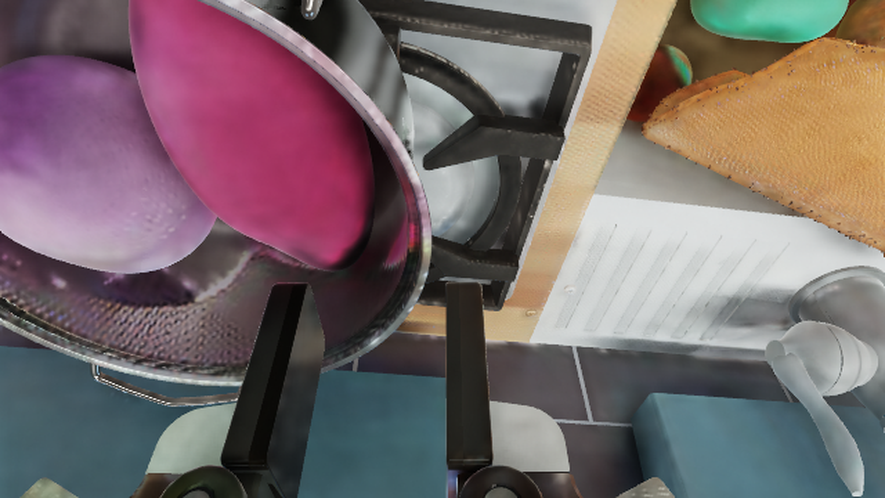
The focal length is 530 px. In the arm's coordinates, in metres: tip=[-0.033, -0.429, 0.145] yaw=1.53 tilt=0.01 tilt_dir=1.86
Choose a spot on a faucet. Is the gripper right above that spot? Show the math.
Faucet: at (849, 340)
Going straight down, the gripper lands at: (399, 115)
Gap right in the image ≈ 0.204 m
Gap up in the image ≈ -0.115 m
Image right, in the arm's axes = (cos(yaw), sin(yaw)) = (cos(1.53), sin(1.53)) = (0.041, 0.999)
Image up, in the arm's axes = (-sin(yaw), cos(yaw)) = (-0.999, 0.041)
Move = gap right × image right + gap up × image up = 0.204 × (0.041, 0.999) + (-0.115) × (-0.999, 0.041) = (0.123, 0.199) m
Target = tip + move = (-0.033, -0.429) + (0.123, 0.199) = (0.090, -0.230) m
Distance to move = √(0.123² + 0.199²) = 0.234 m
Lined up (within 0.02 m)? 0.234 ≥ 0.02, so no
